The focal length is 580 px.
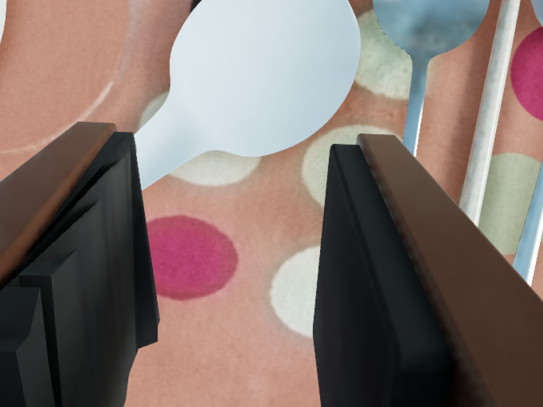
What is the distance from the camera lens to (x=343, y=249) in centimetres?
5.0

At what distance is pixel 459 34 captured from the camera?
0.194m

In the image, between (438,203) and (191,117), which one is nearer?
(438,203)

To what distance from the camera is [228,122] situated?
0.644 ft

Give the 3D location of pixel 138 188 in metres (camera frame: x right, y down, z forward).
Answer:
(-0.014, -0.002, 0.062)

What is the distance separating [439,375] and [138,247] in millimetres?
41

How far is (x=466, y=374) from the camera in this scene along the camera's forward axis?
29mm

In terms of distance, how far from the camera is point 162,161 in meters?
0.197

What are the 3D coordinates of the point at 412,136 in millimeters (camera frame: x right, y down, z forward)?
(46, -22, 189)

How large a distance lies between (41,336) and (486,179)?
0.186m

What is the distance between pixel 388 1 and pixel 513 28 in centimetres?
4.3

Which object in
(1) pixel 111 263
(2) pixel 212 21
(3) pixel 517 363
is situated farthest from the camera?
(2) pixel 212 21

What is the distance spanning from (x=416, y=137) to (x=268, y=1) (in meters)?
0.066

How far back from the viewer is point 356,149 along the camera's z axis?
60 millimetres

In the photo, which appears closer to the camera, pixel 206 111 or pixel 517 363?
pixel 517 363

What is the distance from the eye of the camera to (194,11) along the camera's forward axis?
0.188 metres

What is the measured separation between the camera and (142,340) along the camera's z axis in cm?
6.9
